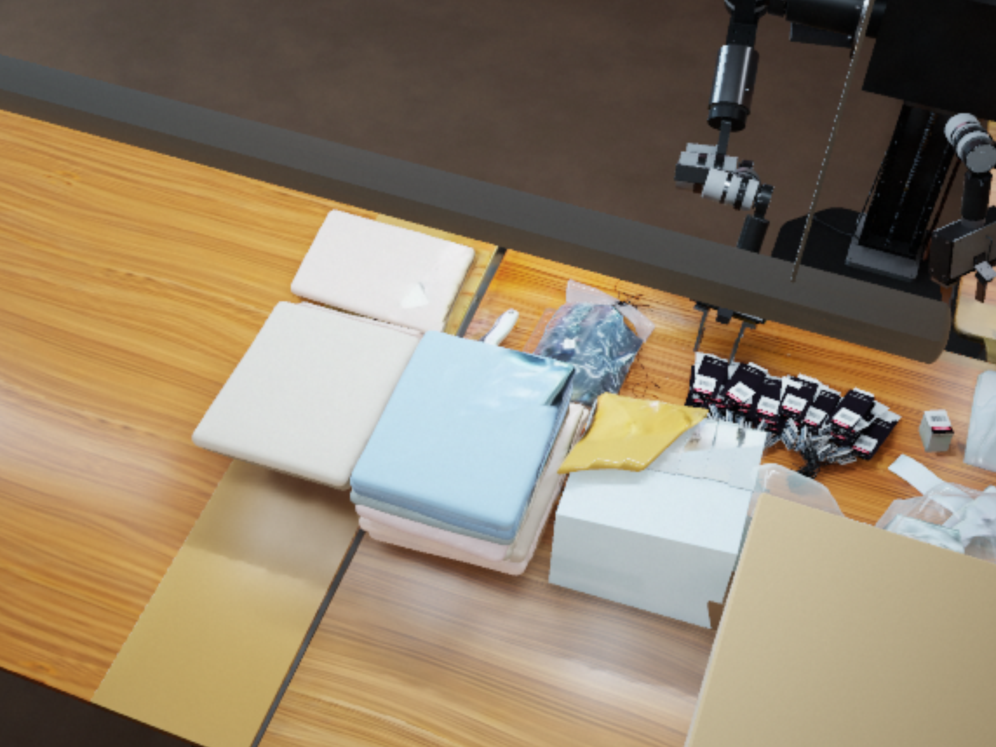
Of the folded shirts at x=427, y=471 and the folded shirt at x=371, y=274, the one farther from the camera is the folded shirt.
Going straight from the folded shirts at x=427, y=471 to the black tag at x=706, y=366 covers 0.7 m.
Width-wise, the folded shirts at x=427, y=471 comes in at 0.3 m.
